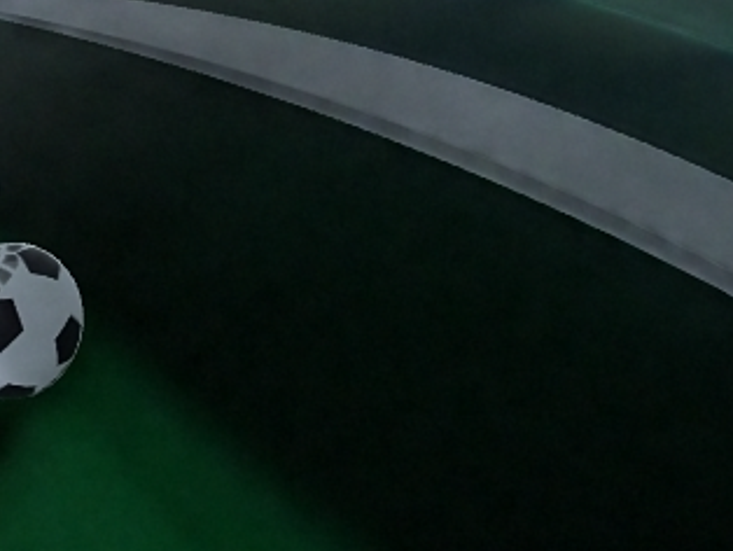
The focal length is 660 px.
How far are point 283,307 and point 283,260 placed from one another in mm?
31

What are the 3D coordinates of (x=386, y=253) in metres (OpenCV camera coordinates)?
(0.009, -0.010, 0.303)

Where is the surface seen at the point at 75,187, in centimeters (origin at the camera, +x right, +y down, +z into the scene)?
(-18.4, -6.1, 39.5)

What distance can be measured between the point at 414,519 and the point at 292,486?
45 millimetres

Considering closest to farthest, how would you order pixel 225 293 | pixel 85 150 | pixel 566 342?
pixel 566 342
pixel 225 293
pixel 85 150

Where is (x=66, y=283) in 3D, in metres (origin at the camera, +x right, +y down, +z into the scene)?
(-0.126, -0.002, 0.260)

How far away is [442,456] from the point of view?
0.221 m

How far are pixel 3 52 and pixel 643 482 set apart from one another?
767 millimetres

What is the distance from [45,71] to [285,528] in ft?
1.780

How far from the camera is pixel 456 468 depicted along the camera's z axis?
0.217m

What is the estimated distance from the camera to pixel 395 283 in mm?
287

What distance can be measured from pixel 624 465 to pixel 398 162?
208 mm

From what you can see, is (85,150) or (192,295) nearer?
(192,295)

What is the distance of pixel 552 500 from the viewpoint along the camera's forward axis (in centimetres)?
20.2

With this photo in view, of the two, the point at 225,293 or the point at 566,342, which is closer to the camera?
the point at 566,342

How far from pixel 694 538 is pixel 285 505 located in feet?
0.456

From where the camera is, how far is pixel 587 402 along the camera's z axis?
22.9 centimetres

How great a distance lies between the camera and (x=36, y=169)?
427 millimetres

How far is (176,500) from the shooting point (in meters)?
0.223

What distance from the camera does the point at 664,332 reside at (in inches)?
9.77

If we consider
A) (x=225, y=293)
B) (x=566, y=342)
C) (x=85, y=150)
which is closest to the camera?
(x=566, y=342)

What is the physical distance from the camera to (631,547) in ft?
0.607
